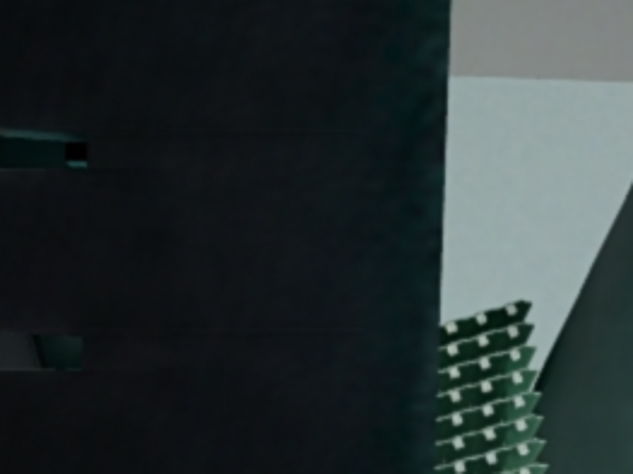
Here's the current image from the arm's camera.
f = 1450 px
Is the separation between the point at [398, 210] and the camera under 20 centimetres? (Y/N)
Y.
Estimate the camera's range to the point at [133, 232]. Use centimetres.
Around 10.9 centimetres.
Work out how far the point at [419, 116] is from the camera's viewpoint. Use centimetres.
Around 11.1 centimetres.
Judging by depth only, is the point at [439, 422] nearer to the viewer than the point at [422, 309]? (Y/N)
N.
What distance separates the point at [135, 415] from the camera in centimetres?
Around 10.8 centimetres.
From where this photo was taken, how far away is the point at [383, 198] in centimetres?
Around 11.0 centimetres.
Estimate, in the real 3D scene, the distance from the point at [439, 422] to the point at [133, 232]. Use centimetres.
Around 102.4 centimetres.
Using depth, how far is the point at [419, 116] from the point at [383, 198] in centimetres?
Around 0.7 centimetres.
